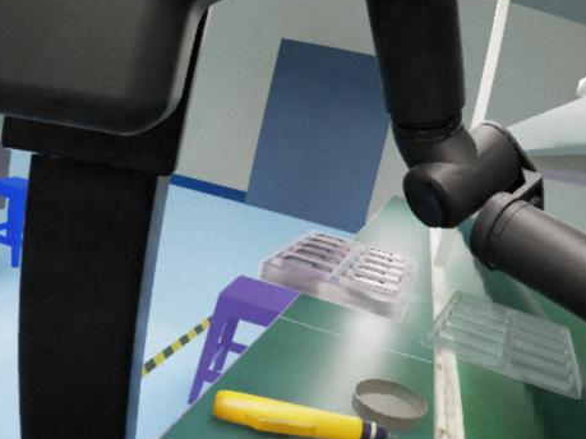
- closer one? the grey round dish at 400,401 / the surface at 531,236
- The surface at 531,236.
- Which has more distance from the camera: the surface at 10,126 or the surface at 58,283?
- The surface at 58,283.
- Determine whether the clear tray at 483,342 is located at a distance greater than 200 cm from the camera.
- No.
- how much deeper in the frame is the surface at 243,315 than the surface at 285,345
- 90.6 cm.
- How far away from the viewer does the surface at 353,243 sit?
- 146.3 cm.
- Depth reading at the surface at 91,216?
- 52.3 cm.
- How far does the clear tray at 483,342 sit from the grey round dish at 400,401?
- 36.0 cm.
